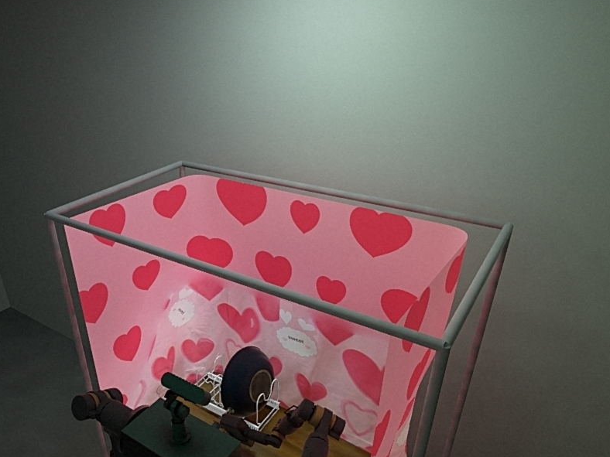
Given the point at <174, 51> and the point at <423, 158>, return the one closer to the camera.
point at <423, 158>
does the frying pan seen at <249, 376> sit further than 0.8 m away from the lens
Yep.
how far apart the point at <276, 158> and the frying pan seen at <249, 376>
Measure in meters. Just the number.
0.91
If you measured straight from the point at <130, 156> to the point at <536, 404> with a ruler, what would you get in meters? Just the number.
2.14
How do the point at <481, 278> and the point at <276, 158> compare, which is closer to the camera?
point at <481, 278>
